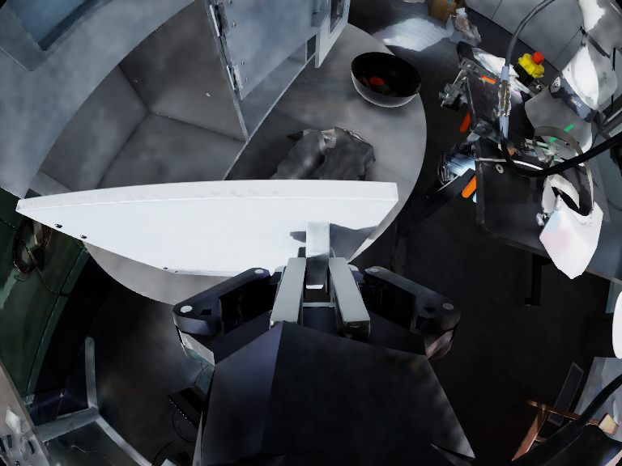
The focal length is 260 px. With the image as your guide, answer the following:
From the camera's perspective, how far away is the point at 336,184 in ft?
0.358

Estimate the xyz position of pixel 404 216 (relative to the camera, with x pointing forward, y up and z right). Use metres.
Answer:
(1.160, 0.076, 0.429)

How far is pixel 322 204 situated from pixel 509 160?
151 millimetres

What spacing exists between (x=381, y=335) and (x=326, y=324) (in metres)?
0.022

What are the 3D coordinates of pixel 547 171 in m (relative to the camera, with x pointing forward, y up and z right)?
(0.119, 0.040, 0.153)

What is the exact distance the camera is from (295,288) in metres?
0.110

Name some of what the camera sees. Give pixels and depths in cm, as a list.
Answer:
- bowl [397,68]: 56.1 cm
- stop button [531,67]: 43.7 cm

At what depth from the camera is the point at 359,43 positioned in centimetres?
64.0

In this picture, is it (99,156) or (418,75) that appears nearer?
(99,156)

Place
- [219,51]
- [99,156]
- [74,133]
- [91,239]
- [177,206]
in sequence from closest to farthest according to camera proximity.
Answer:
1. [177,206]
2. [91,239]
3. [219,51]
4. [74,133]
5. [99,156]

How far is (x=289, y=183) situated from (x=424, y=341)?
0.087 meters

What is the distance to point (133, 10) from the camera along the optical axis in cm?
11.7

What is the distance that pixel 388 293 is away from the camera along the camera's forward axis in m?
0.140

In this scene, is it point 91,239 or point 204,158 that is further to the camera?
point 204,158

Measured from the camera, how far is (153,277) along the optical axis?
1.462 ft

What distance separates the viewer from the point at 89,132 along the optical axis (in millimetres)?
347

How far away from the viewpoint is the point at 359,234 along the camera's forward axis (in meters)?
0.158

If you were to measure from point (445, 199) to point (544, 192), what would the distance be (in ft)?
1.626
